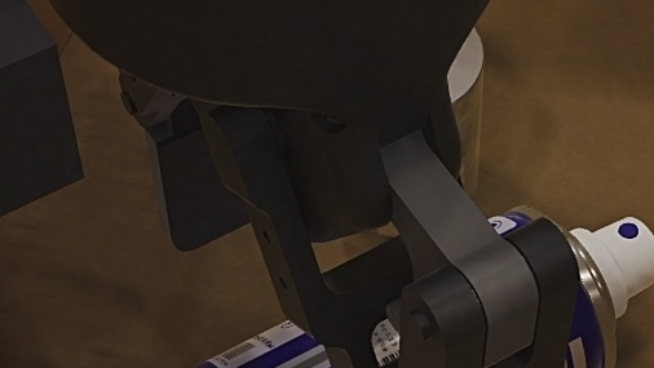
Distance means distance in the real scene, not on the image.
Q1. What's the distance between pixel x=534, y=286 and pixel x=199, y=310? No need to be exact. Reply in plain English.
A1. About 19cm.

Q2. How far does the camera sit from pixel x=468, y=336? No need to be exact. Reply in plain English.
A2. 27cm from the camera.

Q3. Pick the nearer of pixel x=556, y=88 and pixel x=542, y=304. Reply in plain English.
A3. Pixel x=542, y=304 is in front.

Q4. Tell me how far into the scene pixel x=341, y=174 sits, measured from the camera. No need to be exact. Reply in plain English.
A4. Estimated at 28cm.

